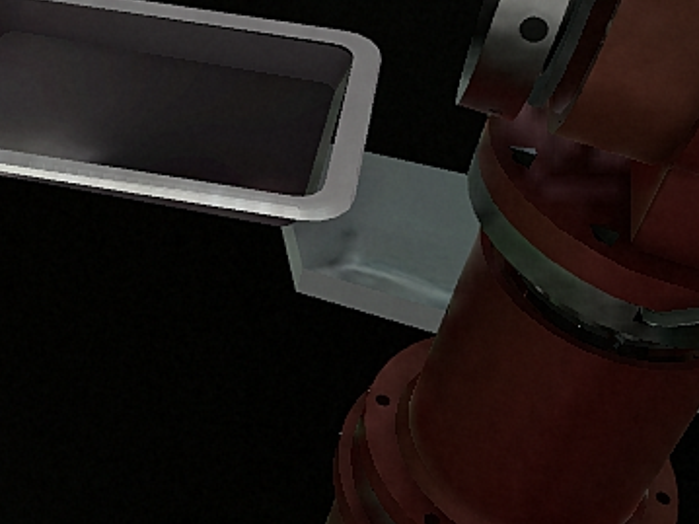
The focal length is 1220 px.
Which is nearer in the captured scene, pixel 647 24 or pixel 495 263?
pixel 647 24

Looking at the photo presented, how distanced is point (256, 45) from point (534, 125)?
0.52m

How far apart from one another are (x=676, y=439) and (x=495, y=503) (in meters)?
0.07

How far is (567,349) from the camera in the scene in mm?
420

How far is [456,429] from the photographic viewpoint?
0.47 meters

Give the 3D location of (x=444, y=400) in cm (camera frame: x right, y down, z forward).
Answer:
(3.6, 5.3, 47.3)

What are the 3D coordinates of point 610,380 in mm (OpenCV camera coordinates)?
(88, 40, 422)

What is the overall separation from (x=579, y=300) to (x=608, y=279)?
0.045 ft

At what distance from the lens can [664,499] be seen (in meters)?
0.52

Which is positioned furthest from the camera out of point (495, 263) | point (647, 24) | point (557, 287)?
point (495, 263)

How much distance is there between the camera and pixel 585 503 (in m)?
0.47

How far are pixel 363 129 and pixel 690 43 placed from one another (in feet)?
1.60

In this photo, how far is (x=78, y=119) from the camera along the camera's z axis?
843 millimetres

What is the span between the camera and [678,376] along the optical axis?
1.390ft

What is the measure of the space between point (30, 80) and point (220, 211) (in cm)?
20.7

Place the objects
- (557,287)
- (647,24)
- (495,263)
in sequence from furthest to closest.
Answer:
(495,263) → (557,287) → (647,24)

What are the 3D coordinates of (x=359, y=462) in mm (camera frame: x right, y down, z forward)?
(4, 83, 511)

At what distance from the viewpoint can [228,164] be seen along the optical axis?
2.697ft

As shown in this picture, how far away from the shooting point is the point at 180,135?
0.84 m

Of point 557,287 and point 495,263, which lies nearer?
point 557,287

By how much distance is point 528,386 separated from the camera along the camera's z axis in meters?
0.44

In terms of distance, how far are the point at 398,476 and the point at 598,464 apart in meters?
0.08
